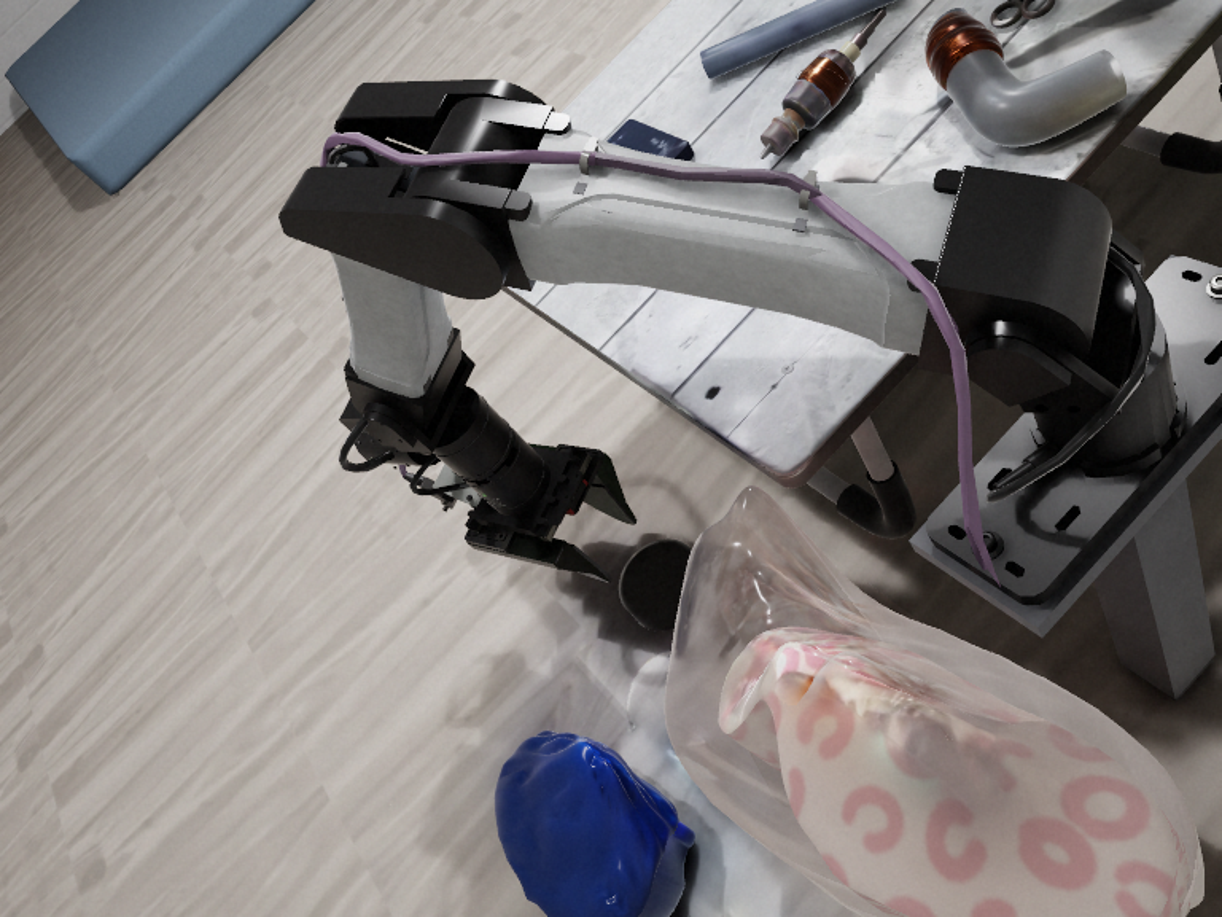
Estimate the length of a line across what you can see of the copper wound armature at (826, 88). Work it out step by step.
True span ~ 3.4 cm
Opposite edges: (806, 66), (838, 101)
Span in the image = sqrt((838 - 806)**2 + (101 - 66)**2) = 47 px
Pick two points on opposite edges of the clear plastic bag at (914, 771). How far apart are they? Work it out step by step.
True span ~ 16.4 cm
Opposite edges: (833, 897), (993, 652)
Span in the image = sqrt((993 - 833)**2 + (897 - 652)**2) = 293 px
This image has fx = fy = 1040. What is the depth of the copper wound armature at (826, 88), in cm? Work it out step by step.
Distance from the camera = focal length * true span / span in the image = 1040 * 3.4 / 47 = 75.2 cm
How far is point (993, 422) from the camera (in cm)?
90.7
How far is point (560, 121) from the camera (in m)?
0.500
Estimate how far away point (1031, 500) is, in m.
0.509
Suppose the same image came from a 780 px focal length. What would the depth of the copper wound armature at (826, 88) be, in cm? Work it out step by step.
Distance from the camera = focal length * true span / span in the image = 780 * 3.4 / 47 = 56.4 cm
